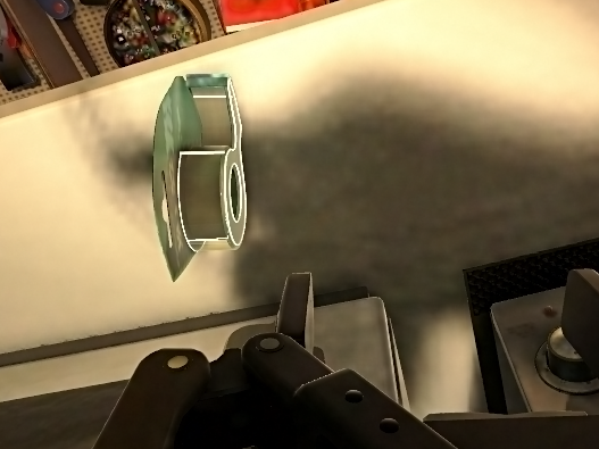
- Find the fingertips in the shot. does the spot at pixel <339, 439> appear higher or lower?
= lower
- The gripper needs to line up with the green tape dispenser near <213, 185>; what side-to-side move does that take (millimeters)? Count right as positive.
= -89
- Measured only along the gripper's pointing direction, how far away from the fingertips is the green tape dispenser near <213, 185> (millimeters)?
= 104
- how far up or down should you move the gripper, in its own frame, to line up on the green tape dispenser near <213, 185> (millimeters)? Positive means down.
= -6
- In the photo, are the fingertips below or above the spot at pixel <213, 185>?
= below
